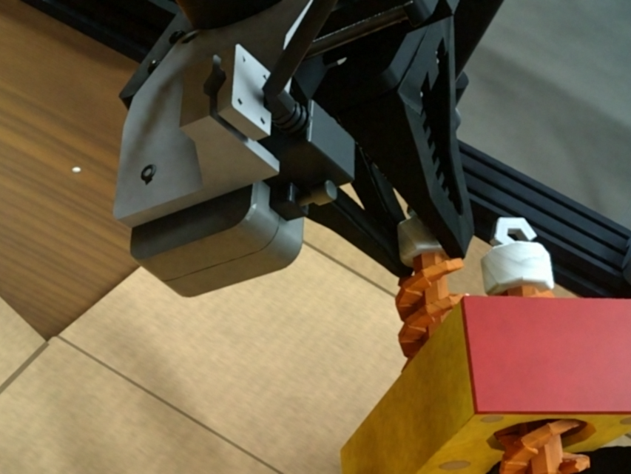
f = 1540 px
- Estimate depth: the orange spiral toy at pixel (506, 258). Give it in inches.
- Approx. 16.7 inches.
- What's the camera depth reading for the surface at (523, 469)? Give it in inches.
- Approx. 16.0 inches.
- What depth would a depth sensor at the camera report for the surface at (12, 252)? Give it in inches.
- Approx. 23.6 inches.
- What's the z-distance of the surface at (158, 35) from the camera? Give it in inches.
- Approx. 30.1 inches.
